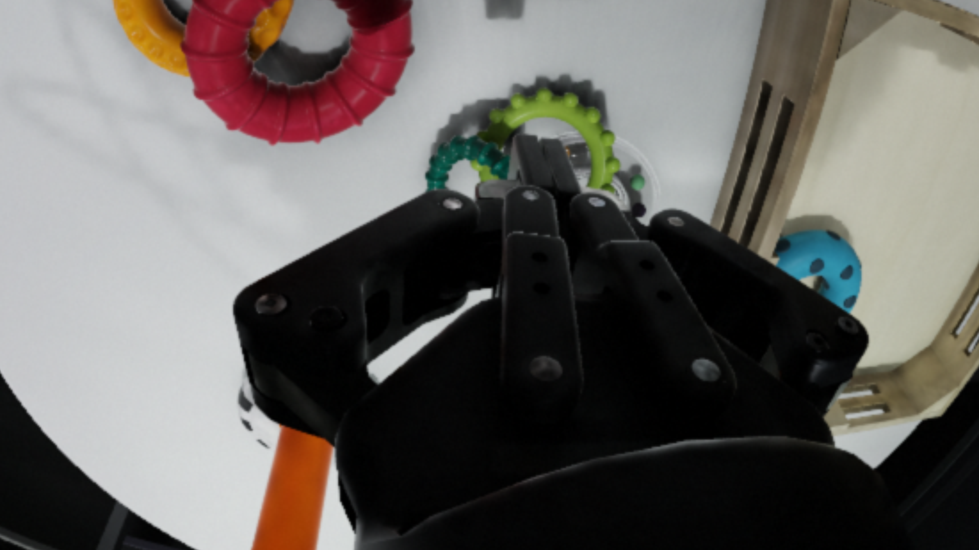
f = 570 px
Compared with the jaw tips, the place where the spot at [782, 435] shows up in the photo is lower.
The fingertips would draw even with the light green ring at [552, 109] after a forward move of 77 mm.
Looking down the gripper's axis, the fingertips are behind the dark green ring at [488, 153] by 61 mm.
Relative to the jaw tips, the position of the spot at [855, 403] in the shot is lower.
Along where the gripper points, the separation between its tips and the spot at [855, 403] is 64 mm.
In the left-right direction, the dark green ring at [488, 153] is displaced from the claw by 10 mm left.
